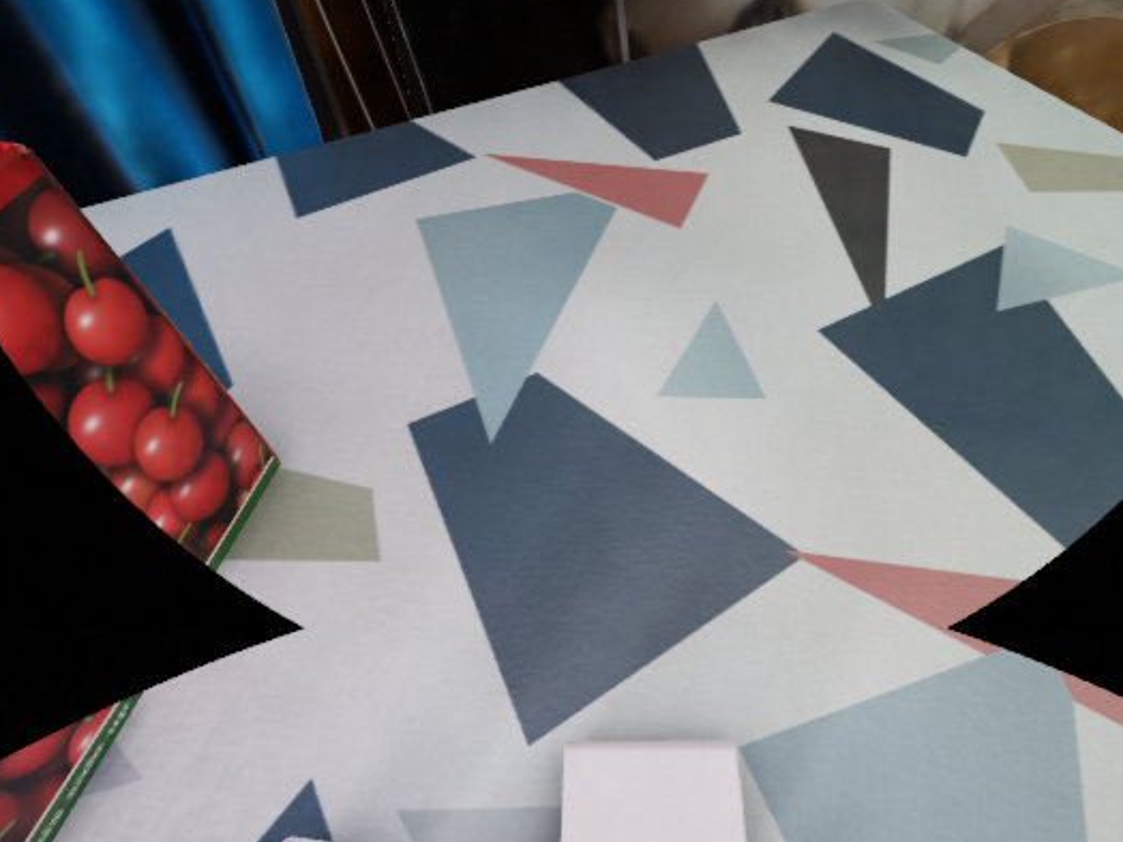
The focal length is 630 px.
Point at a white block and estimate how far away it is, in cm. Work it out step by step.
Pixel: (671, 787)
Edge pixels: (561, 818), (743, 818)
Apparent span = 743 - 561 = 182 px
True span: about 4.4 cm
Distance = focal length * true span / apparent span = 630 * 4.4 / 182 = 15.2 cm
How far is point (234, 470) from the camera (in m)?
0.212
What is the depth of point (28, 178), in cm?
13.7
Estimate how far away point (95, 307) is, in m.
0.156
